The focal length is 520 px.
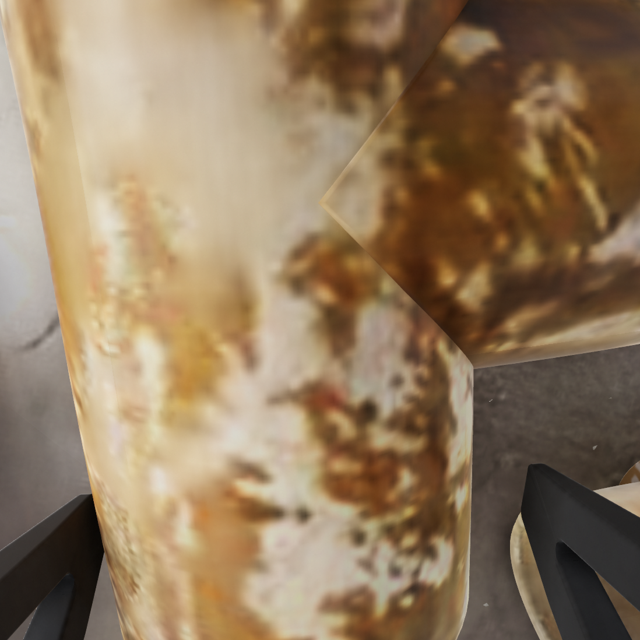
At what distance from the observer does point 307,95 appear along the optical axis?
63 millimetres

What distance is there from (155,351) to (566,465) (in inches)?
7.37

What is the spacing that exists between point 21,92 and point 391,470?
0.08 m

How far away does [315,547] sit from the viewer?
8.1 cm

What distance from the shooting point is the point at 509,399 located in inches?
7.78

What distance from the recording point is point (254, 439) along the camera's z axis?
0.07 m

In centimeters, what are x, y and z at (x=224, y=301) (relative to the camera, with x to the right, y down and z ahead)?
(-1.3, -0.2, 7.0)

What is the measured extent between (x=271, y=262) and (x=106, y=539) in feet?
0.21

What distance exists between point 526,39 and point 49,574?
0.11m

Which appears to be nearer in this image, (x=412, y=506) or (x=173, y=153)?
(x=173, y=153)

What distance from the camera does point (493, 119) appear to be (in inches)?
2.83

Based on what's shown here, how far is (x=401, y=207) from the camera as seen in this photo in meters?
0.07

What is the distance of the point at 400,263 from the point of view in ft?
0.24

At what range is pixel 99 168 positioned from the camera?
69 millimetres

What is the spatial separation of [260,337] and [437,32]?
4.8 centimetres

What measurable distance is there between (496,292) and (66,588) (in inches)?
3.69

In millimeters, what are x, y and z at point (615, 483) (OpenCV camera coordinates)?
(118, 65, 215)

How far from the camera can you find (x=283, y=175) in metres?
0.07

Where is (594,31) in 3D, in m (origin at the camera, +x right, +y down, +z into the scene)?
(0.041, -0.043, 0.078)

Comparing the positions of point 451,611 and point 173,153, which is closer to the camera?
point 173,153
